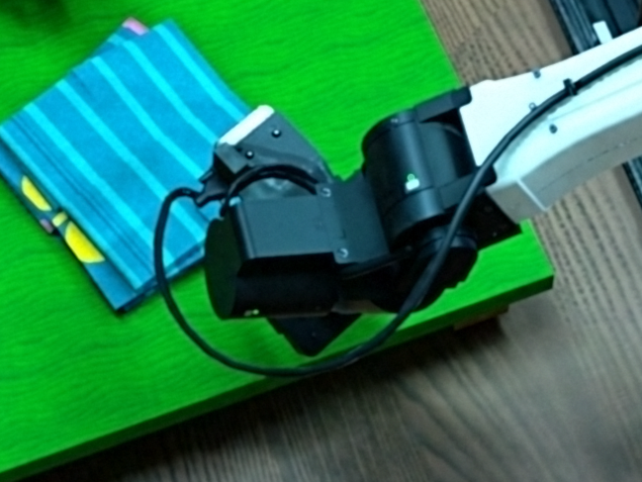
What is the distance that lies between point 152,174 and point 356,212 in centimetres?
31.7

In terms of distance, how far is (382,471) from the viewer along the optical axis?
1743mm

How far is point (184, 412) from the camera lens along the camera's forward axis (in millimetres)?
1693

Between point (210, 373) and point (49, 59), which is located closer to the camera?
point (210, 373)

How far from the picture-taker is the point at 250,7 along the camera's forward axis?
6.013 ft

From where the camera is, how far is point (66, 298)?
5.662ft

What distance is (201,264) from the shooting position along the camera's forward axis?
68.34 inches

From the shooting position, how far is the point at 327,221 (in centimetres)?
143.9

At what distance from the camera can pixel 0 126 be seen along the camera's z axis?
69.32 inches

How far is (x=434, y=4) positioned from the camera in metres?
1.919

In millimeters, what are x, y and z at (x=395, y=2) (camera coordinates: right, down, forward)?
(51, -162, 1832)

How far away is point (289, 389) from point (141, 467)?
0.361ft

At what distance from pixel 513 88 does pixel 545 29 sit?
0.518 metres

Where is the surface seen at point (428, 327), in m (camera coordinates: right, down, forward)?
(0.069, 0.055, 1.723)

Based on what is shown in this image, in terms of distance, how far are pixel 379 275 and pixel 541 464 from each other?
331 millimetres

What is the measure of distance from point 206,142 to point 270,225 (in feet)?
1.087

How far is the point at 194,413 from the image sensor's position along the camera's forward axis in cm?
170.0

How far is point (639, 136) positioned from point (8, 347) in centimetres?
50.0

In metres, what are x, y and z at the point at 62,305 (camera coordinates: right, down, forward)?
(-0.165, 0.041, 1.723)
